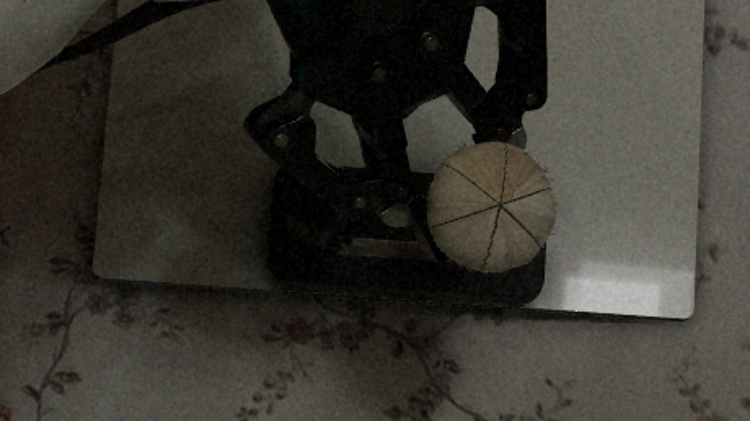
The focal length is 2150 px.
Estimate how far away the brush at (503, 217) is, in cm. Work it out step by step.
Physical span ≈ 5.7 cm
Edge pixels: (437, 168), (543, 247)
Span in pixels = √((543 − 437)² + (247 − 168)²) = 132 px
Depth = focal length × physical span / span in pixels = 2150 × 5.7 / 132 = 92.8 cm
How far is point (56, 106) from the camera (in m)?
1.09
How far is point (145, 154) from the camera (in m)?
1.07
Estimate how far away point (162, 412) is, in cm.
105.7
